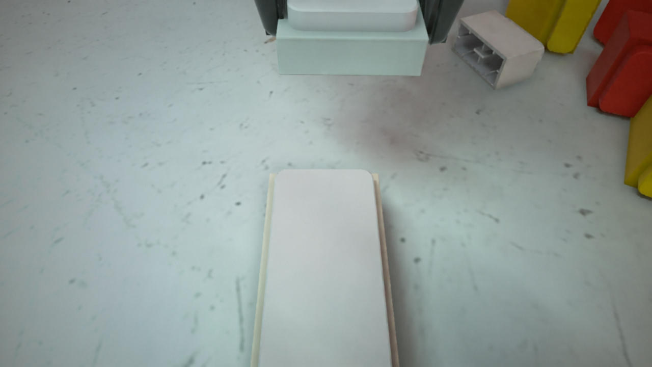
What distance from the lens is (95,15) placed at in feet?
0.694

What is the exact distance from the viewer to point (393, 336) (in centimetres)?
9.5

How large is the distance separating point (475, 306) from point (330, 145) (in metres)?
0.074

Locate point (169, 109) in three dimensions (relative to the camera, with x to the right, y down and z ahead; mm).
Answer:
(-62, -29, 169)

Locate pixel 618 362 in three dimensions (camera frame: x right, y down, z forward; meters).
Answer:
(0.076, 0.046, 0.110)

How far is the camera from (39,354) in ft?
0.360

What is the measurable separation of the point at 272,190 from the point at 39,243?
0.075 metres

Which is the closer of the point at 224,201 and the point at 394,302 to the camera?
the point at 394,302

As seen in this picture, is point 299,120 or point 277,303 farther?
point 299,120

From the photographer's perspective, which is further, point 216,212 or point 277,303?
point 216,212

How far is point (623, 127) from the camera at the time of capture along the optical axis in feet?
0.545

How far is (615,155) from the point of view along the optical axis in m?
0.156

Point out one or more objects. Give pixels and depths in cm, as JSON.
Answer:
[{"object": "long white toy brick", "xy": [307, 234], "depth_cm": 10.5}, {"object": "small white toy brick", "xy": [490, 36], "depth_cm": 17.6}]

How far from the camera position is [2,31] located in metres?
0.201

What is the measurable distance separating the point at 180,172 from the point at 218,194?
18mm

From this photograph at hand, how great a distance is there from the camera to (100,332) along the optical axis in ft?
0.372

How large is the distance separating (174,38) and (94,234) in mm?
107

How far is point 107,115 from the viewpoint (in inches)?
6.55
